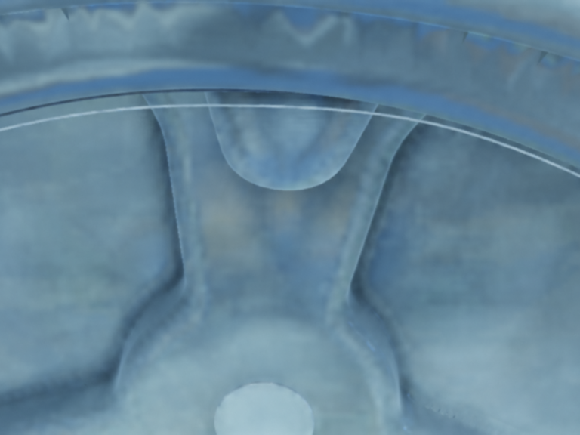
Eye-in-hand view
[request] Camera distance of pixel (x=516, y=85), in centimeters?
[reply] 10.3 centimeters
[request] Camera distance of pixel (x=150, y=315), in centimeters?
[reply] 22.1 centimeters
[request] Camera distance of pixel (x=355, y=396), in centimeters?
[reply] 22.0 centimeters
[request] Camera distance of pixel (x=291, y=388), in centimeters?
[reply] 21.8 centimeters
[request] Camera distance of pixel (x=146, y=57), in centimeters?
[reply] 10.2 centimeters
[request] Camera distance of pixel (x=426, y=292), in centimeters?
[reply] 22.7 centimeters
